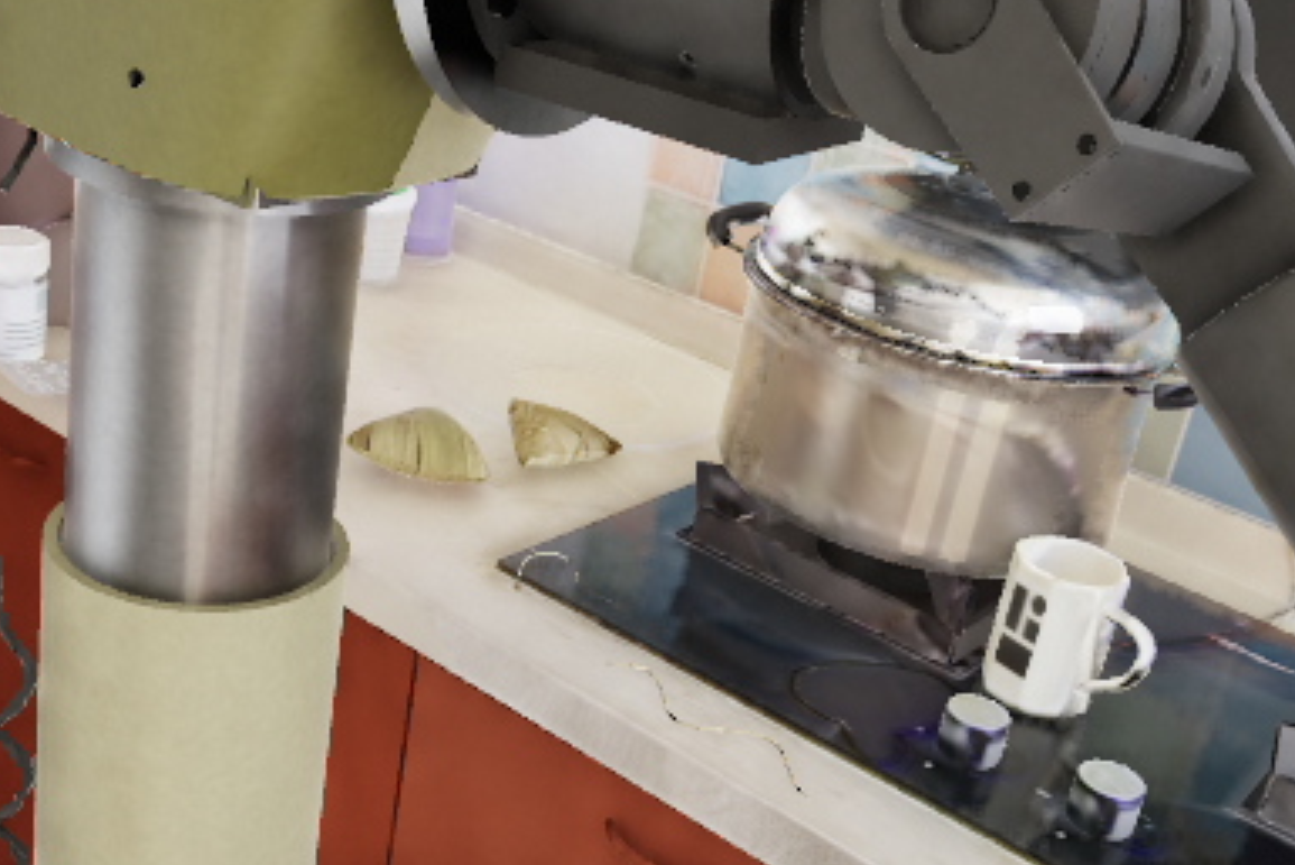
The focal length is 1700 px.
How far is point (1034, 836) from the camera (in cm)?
100.2
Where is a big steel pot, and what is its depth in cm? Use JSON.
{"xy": [788, 419], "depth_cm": 117.1}
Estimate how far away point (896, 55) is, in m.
0.485
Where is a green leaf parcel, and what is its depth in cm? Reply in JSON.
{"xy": [560, 435], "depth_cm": 137.5}
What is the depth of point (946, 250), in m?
1.092
